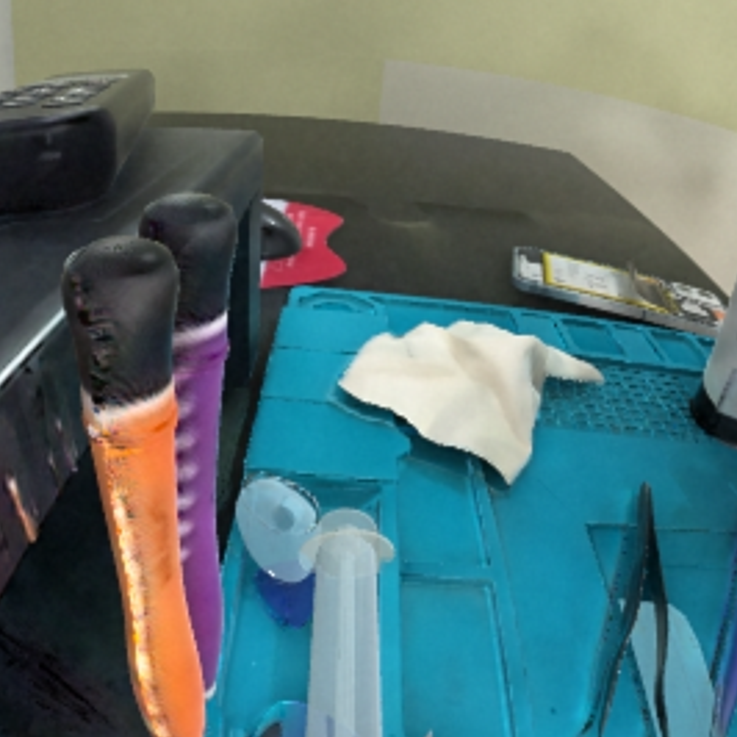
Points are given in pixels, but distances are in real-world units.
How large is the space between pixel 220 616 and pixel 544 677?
0.11 meters

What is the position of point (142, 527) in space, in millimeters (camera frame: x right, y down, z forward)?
(-25, 18, 68)

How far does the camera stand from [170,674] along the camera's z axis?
8.4 centimetres

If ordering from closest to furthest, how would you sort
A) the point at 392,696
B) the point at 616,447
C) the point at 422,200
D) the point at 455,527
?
1. the point at 392,696
2. the point at 455,527
3. the point at 616,447
4. the point at 422,200

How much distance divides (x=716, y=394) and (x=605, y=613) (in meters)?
0.14

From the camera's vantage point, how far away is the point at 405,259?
17.58 inches

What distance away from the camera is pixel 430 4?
0.90 m

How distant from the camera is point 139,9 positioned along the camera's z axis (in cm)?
90.4

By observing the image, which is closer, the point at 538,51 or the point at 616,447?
the point at 616,447

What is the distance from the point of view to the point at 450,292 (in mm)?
404

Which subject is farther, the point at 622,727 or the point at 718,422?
the point at 718,422

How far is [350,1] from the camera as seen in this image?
2.947 feet

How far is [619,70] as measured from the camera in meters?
0.92

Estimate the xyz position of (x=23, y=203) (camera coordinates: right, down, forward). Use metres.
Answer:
(-0.082, -0.042, 0.141)

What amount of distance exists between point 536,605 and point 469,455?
7.1 cm

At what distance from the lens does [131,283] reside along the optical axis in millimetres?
52

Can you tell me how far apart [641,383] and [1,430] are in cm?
31.6
